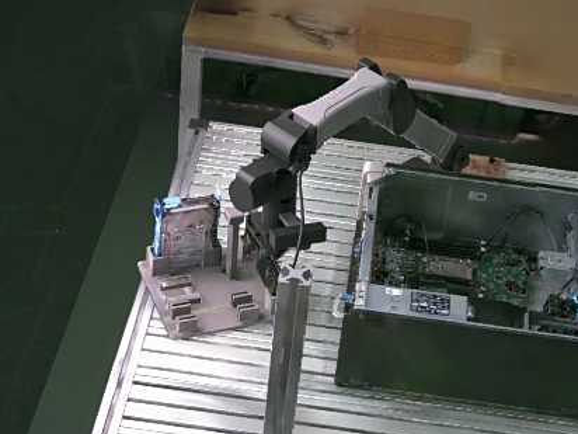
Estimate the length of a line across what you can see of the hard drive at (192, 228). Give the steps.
Actual size ≈ 10.9 cm
Edge pixels: (156, 228), (217, 228)
Apparent size = 217 − 156 = 61 px
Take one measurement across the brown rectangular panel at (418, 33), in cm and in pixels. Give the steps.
Actual size ≈ 25.7 cm
Edge pixels: (362, 25), (466, 40)
Apparent size = √((466 − 362)² + (40 − 25)²) = 105 px
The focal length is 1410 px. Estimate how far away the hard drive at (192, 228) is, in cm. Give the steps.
Distance = focal length × actual size / apparent size = 1410 × 10.9 / 61 = 252.0 cm
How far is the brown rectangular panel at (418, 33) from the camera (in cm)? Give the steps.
Distance = focal length × actual size / apparent size = 1410 × 25.7 / 105 = 345.1 cm
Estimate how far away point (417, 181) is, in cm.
255.8
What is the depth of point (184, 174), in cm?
276.1
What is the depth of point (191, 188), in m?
2.708
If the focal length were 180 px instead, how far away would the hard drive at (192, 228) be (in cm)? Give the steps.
Distance = focal length × actual size / apparent size = 180 × 10.9 / 61 = 32.2 cm
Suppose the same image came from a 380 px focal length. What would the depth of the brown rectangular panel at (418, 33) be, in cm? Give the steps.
Distance = focal length × actual size / apparent size = 380 × 25.7 / 105 = 93.0 cm
